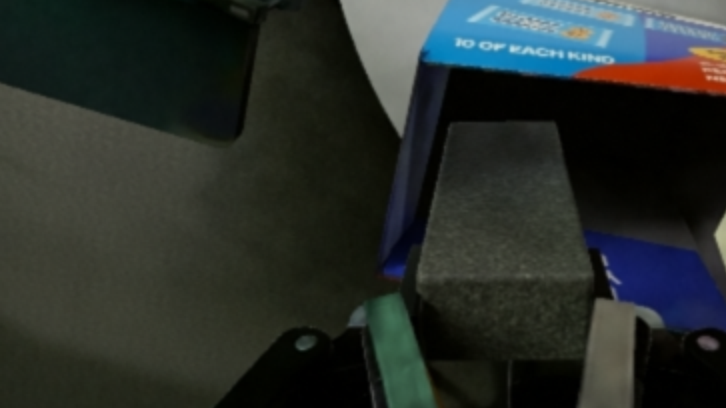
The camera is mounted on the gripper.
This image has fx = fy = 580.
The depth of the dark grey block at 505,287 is 16 centimeters.
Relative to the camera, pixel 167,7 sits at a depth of 64 centimeters.
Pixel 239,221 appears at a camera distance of 196 centimeters.
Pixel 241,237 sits 199 centimeters from the camera.
